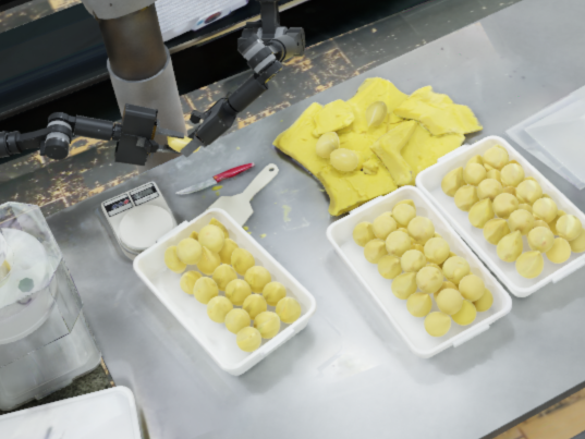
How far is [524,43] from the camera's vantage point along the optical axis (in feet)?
9.388

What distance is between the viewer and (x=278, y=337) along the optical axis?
225.8cm

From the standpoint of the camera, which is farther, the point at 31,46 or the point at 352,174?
the point at 31,46

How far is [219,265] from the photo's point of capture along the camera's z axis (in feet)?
7.973

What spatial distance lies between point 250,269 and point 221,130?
1.103 feet

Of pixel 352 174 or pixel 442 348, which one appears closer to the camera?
pixel 442 348

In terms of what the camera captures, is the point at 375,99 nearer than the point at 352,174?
No

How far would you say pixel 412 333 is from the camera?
2336mm

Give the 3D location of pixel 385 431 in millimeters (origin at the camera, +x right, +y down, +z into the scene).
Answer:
(200, 460, 2203)

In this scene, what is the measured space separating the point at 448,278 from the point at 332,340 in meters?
0.301

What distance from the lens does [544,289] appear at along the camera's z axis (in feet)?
7.838

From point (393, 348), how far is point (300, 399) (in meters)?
0.247

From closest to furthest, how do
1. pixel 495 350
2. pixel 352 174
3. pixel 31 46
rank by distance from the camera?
1. pixel 495 350
2. pixel 352 174
3. pixel 31 46

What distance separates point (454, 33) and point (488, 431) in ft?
3.996

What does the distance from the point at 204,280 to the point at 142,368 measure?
0.817 ft

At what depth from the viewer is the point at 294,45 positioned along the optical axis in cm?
250.2

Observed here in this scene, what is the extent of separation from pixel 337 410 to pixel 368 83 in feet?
3.178

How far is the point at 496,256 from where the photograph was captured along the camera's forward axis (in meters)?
2.447

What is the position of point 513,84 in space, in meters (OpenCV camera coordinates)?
(0.600, -0.367, 2.772)

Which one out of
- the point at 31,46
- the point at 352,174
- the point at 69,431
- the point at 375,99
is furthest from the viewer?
the point at 31,46

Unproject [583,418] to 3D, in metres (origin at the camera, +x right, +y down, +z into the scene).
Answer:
(0.850, 0.583, 2.997)

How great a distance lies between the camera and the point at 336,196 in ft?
8.369

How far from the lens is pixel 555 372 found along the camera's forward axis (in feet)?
7.425
